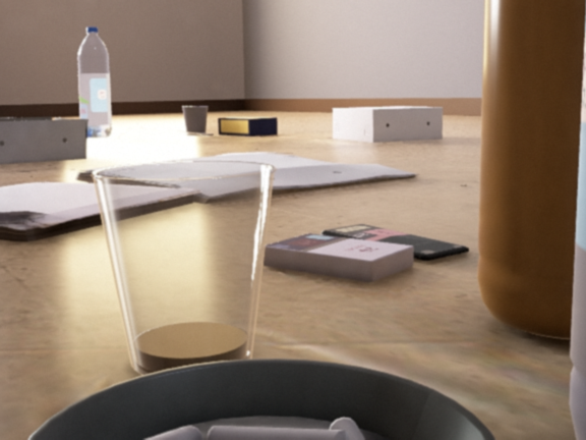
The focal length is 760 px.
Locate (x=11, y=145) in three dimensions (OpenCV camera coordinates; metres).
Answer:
(-0.526, -0.140, 1.407)

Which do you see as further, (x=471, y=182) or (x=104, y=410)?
(x=471, y=182)

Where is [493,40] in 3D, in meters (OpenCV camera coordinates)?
(0.098, -0.088, 0.374)

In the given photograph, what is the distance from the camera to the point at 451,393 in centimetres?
31.5

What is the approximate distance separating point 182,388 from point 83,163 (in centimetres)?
123.4

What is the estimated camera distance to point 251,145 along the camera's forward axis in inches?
71.26

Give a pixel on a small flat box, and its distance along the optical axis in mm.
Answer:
(369, 263), 492 mm

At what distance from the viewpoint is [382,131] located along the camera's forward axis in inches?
71.34

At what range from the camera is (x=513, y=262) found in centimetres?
37.5

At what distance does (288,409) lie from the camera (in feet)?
0.769

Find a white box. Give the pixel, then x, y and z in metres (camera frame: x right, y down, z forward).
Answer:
(354, 127), at (0.151, -0.227, 1.877)

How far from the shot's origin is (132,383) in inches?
8.81

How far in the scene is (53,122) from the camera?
144.0cm

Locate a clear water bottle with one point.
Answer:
(90, 67)

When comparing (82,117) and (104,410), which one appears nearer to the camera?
(104,410)

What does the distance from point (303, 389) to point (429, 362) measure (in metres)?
0.131

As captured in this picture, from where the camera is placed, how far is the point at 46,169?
129.8 cm

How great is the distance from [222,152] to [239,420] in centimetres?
139.9

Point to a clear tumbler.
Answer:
(188, 242)

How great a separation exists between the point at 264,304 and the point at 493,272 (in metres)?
0.137
